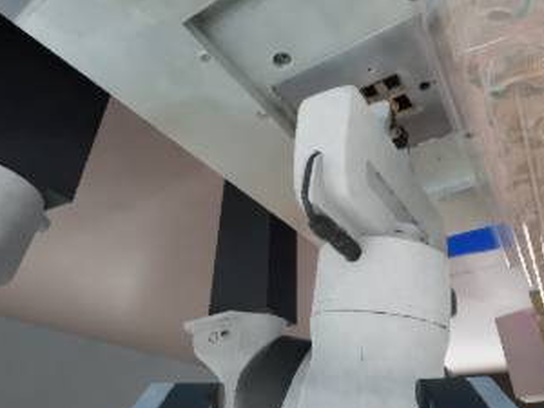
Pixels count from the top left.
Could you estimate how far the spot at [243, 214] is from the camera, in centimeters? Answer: 94.1 cm
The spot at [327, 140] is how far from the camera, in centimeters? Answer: 21.4 cm
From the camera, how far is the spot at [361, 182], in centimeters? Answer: 21.4 cm
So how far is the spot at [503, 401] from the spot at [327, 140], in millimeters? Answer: 163 mm
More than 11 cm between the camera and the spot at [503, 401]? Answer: no
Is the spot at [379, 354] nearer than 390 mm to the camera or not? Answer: yes
